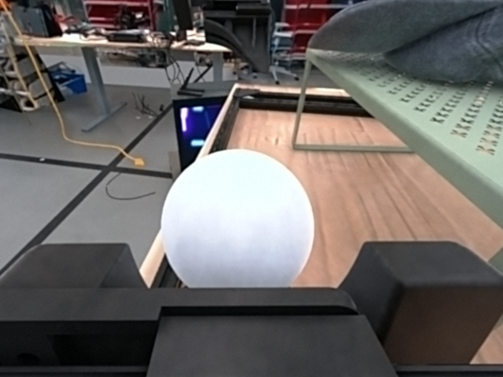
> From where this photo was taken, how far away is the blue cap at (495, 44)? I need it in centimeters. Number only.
15.9
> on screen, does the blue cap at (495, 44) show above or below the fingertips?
above
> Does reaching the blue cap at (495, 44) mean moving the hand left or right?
right
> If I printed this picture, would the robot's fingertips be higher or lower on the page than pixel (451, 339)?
higher
